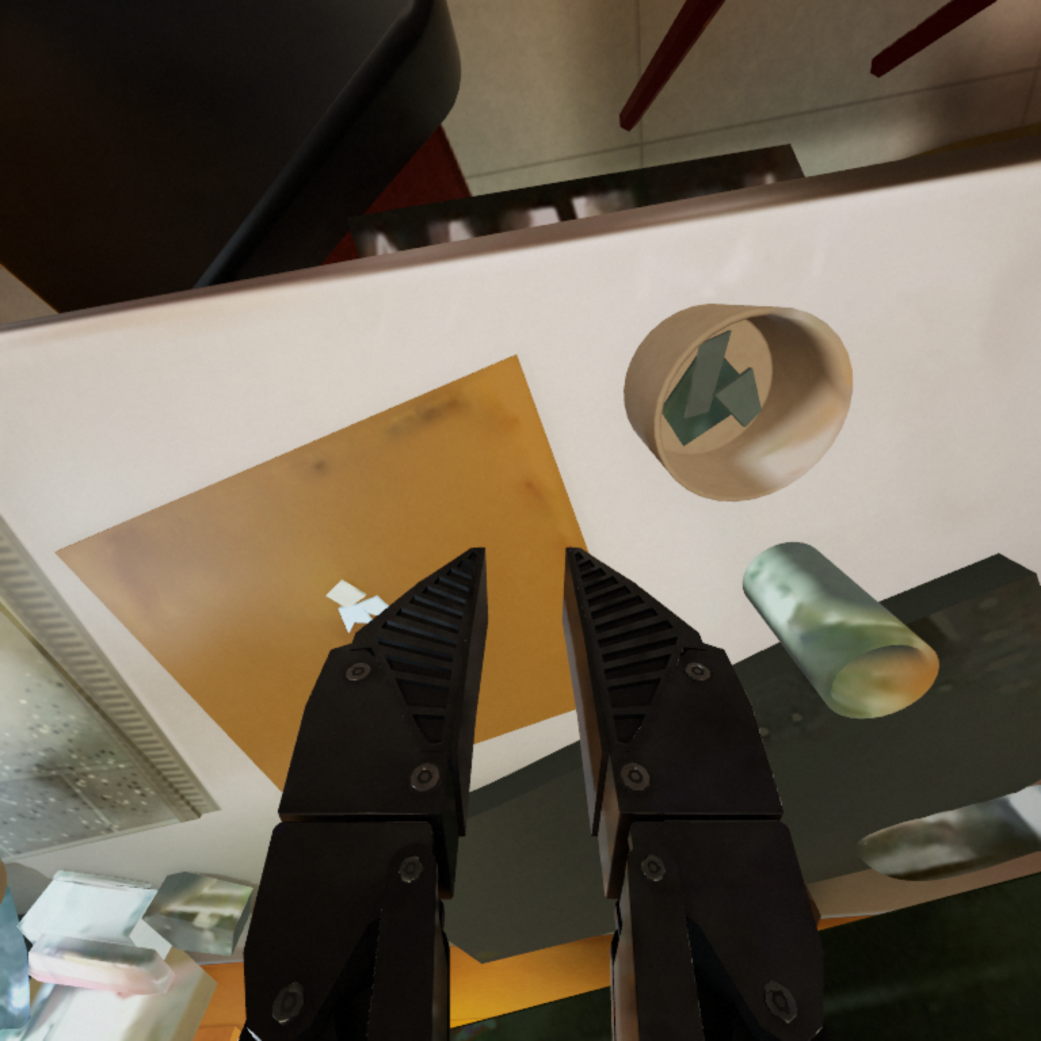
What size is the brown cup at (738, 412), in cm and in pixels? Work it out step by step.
True size: about 5.9 cm
Edges: (738, 305), (738, 501)
Size in pixels = 501 - 305 = 196 px
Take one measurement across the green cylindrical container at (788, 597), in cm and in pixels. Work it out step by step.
True size: about 3.8 cm
Edges: (801, 670), (867, 593)
Size in pixels = sqrt((867 - 801)^2 + (670 - 593)^2) = 101 px
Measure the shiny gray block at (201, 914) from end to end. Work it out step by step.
True size: about 6.8 cm
Edges: (150, 903), (245, 925)
Size in pixels = sqrt((245 - 150)^2 + (925 - 903)^2) = 98 px
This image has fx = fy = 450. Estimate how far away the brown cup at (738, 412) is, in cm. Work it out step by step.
Distance from the camera = focal length * true size / size in pixels = 450 * 5.9 / 196 = 13.5 cm
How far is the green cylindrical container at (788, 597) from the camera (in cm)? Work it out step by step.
Distance from the camera = focal length * true size / size in pixels = 450 * 3.8 / 101 = 16.9 cm
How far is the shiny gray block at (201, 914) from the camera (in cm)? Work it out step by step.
Distance from the camera = focal length * true size / size in pixels = 450 * 6.8 / 98 = 31.2 cm
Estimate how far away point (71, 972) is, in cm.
32.0
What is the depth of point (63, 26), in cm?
42.9
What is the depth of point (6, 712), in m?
0.253
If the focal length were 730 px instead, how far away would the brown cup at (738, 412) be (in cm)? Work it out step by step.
Distance from the camera = focal length * true size / size in pixels = 730 * 5.9 / 196 = 22.0 cm
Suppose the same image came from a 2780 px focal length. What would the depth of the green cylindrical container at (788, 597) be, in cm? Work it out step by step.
Distance from the camera = focal length * true size / size in pixels = 2780 * 3.8 / 101 = 104.6 cm
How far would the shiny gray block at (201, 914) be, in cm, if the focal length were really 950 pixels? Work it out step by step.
Distance from the camera = focal length * true size / size in pixels = 950 * 6.8 / 98 = 65.9 cm
